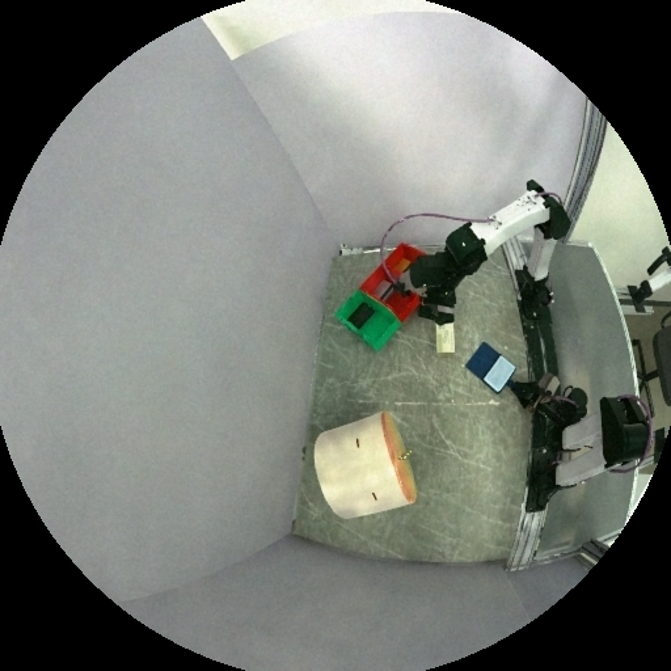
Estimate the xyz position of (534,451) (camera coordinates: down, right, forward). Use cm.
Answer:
(32.9, 56.4, 45.6)

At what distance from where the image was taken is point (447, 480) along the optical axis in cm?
53.9

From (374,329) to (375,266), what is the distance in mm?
276

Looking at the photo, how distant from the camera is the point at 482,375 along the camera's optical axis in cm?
61.6

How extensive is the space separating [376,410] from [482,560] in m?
0.618

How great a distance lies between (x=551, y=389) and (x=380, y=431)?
430 millimetres

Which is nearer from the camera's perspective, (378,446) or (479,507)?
(378,446)

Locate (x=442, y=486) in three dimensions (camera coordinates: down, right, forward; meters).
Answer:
(0.429, 0.303, 0.536)

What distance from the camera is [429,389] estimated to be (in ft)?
2.183

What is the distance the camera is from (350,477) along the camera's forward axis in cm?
40.6

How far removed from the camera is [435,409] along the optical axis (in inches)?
25.03

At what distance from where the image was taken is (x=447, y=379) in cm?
65.7

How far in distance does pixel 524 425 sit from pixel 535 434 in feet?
0.161

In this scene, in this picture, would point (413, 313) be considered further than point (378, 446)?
Yes

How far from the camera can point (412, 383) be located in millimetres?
692

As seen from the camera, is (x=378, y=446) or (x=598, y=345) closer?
(x=378, y=446)

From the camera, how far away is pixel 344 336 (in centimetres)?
83.9
